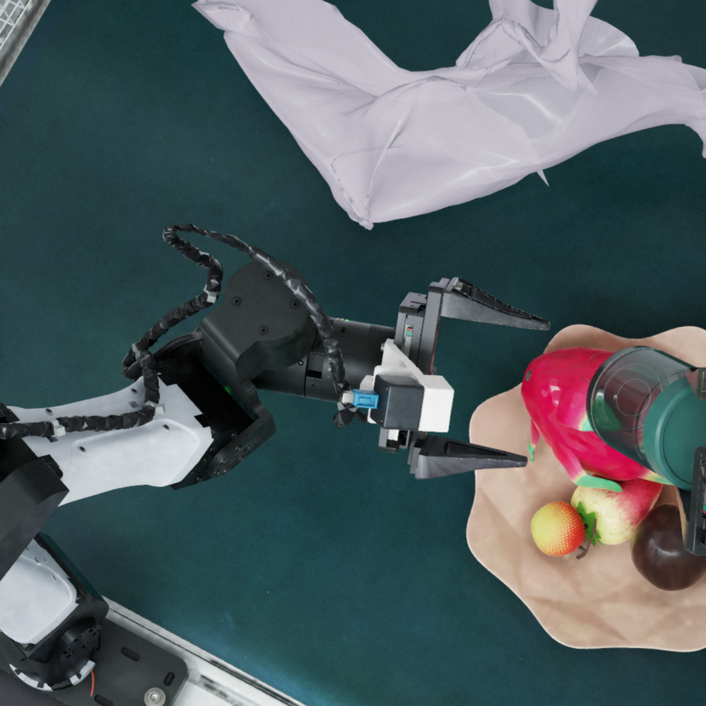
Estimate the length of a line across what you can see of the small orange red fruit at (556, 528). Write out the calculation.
Actual size ≈ 4.6 cm
Opposite edges: (533, 516), (590, 545)
Size in pixels = sqrt((590 - 533)^2 + (545 - 516)^2) = 64 px
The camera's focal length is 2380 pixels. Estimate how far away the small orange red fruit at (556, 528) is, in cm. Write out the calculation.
Depth = focal length * actual size / size in pixels = 2380 * 4.6 / 64 = 171.1 cm
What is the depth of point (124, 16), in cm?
195.4
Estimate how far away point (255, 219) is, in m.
1.890
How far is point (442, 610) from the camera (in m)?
1.784
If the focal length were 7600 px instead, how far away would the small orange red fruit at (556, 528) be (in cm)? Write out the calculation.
Depth = focal length * actual size / size in pixels = 7600 * 4.6 / 64 = 546.2 cm
